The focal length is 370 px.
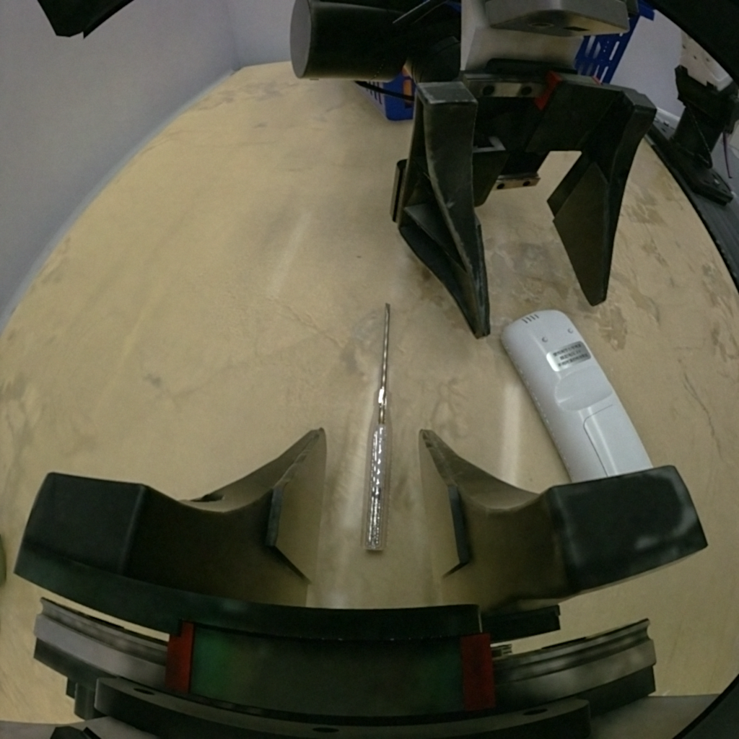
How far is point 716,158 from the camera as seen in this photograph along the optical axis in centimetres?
36.2

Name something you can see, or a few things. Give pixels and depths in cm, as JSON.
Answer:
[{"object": "white remote control", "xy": [535, 352], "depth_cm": 17.9}, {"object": "white battery cover", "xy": [618, 434], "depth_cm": 15.1}]

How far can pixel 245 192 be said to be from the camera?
0.285 metres

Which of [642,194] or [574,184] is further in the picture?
[642,194]

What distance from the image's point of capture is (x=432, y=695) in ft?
0.075

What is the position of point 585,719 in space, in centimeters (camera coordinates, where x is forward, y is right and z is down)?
(1.8, 1.9, 3.1)

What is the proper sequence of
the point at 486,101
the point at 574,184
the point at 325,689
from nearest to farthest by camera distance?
the point at 325,689, the point at 486,101, the point at 574,184

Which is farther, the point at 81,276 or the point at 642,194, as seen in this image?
the point at 642,194

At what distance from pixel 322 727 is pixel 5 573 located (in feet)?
0.949

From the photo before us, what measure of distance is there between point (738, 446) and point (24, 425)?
514 mm

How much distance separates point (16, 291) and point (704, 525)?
0.633 metres

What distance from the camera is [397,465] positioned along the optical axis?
173 millimetres

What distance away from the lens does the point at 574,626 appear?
0.128 m

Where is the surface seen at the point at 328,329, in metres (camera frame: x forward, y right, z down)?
(0.211, -0.024, -0.023)

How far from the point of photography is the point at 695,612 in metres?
0.117

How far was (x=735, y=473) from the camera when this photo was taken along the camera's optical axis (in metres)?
0.152

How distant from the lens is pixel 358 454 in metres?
0.176

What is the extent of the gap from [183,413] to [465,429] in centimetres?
15.4
